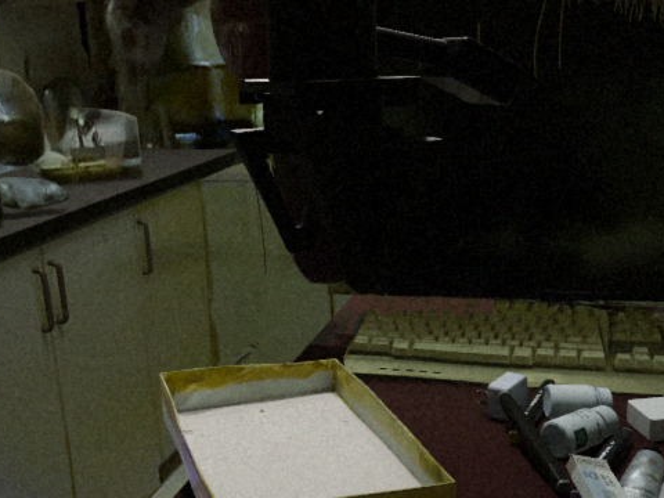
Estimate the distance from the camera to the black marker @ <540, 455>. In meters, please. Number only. 0.753
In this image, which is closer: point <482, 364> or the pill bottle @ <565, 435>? pill bottle @ <565, 435>
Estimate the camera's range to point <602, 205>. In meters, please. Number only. 1.030
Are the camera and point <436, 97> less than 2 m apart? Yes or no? Yes.
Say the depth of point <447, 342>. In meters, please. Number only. 1.011
